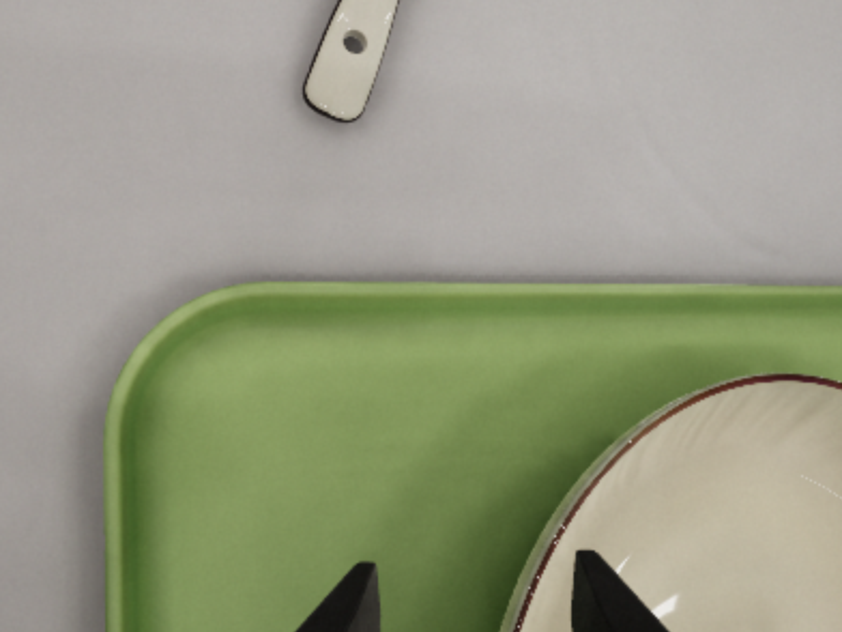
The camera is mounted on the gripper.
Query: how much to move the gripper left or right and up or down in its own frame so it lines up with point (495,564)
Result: 0.7 cm to the right, 4.9 cm down.
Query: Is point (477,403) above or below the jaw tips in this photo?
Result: Above.
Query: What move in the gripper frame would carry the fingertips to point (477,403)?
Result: 0.1 cm to the right, 1.3 cm down, 8.0 cm forward.
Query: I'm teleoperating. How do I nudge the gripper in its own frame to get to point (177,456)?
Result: 6.8 cm to the left, 1.0 cm down, 4.5 cm forward.
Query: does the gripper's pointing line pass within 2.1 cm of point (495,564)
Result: No.
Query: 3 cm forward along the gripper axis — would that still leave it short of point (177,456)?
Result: Yes.
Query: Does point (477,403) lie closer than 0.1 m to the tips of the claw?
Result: Yes.
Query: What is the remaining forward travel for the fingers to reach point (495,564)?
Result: 5.8 cm.
